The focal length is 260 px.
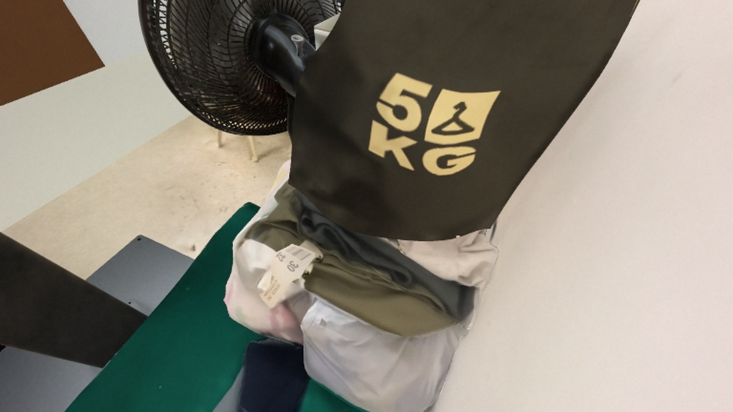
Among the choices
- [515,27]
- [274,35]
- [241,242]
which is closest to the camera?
[515,27]

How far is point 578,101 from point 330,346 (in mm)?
355

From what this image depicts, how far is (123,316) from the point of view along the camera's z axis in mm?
677

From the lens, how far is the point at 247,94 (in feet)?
2.12

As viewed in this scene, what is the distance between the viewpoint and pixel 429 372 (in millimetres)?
342

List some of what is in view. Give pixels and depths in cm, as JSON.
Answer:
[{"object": "folded olive garment", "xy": [348, 294], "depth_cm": 32.7}, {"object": "clothing tag", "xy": [291, 268], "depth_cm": 33.0}]

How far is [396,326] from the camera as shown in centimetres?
31.7

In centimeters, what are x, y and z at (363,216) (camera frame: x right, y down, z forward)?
(-0.4, 1.2, 31.8)

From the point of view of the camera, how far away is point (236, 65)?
1.847 ft

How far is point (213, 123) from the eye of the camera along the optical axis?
1.992ft

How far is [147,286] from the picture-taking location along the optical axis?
90.0cm

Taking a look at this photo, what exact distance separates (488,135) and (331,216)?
0.638 feet

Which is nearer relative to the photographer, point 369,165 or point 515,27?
point 515,27

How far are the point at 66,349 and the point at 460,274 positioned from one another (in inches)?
33.01

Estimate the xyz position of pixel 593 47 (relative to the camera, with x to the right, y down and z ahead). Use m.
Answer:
(0.176, -0.124, 0.205)

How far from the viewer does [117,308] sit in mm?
654

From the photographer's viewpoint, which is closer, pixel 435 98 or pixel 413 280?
pixel 435 98
